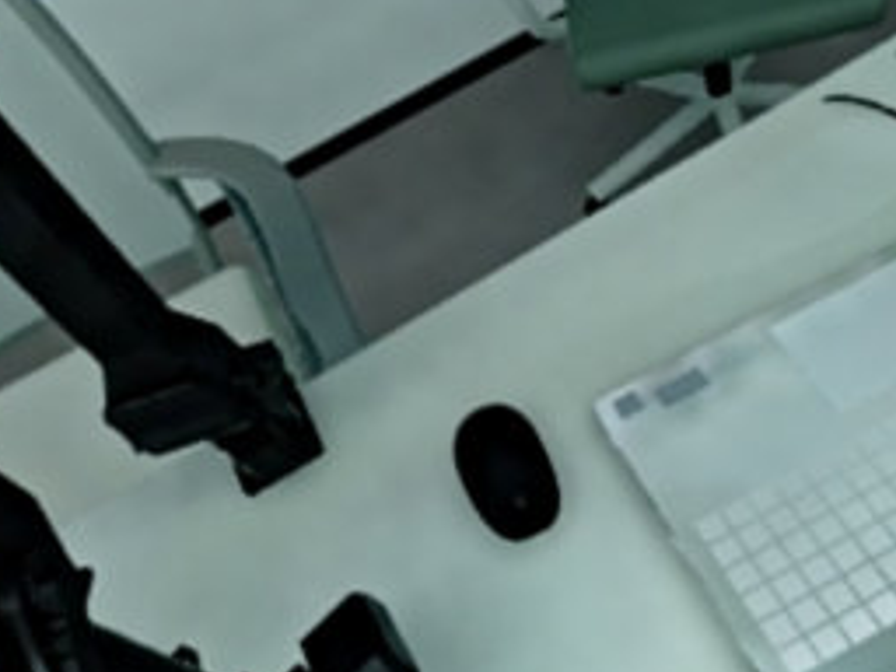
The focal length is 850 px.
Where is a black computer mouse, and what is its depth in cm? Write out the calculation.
Position in the image: (509, 498)
Opposite edges: (479, 406), (532, 538)
Apparent span = sqrt((532 - 479)^2 + (538 - 406)^2) = 142 px
Actual span: about 9.6 cm
Distance = focal length * actual span / apparent span = 850 * 9.6 / 142 = 57.5 cm
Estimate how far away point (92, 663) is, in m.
0.310
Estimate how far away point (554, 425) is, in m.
0.599
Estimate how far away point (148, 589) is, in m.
0.600
